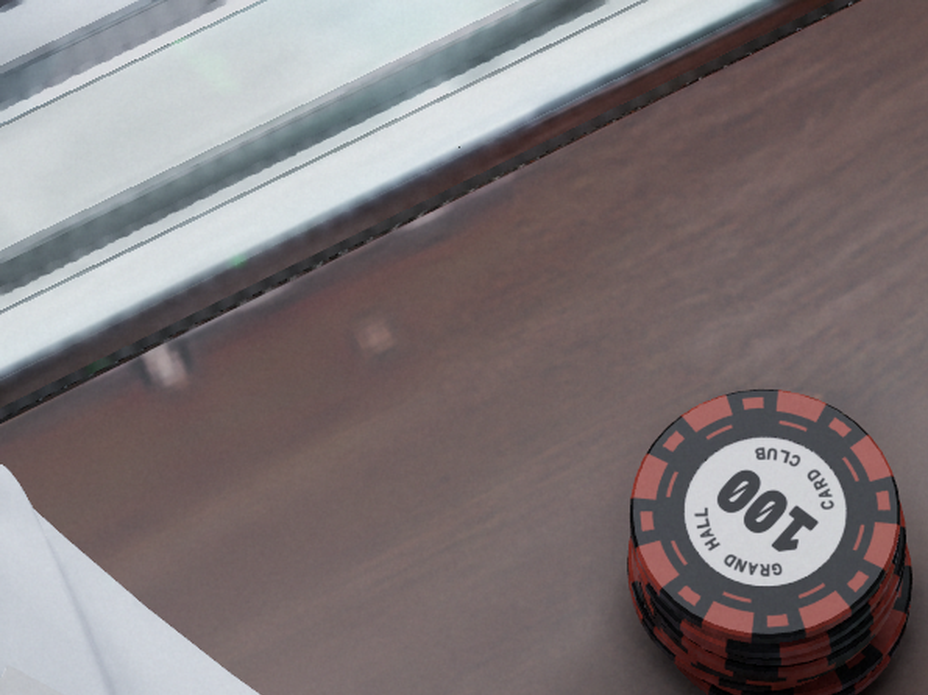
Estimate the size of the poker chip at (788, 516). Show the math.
Real size: about 4.0 cm
Edges: (630, 516), (899, 516)
Size in pixels = 899 - 630 = 269 px
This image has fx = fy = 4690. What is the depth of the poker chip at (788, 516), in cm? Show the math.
Distance = focal length * real size / size in pixels = 4690 * 4.0 / 269 = 69.7 cm
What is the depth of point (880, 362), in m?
0.74
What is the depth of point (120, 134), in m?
0.75
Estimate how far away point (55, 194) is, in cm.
74.7
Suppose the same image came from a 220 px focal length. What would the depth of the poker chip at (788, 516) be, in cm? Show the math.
Distance = focal length * real size / size in pixels = 220 * 4.0 / 269 = 3.3 cm
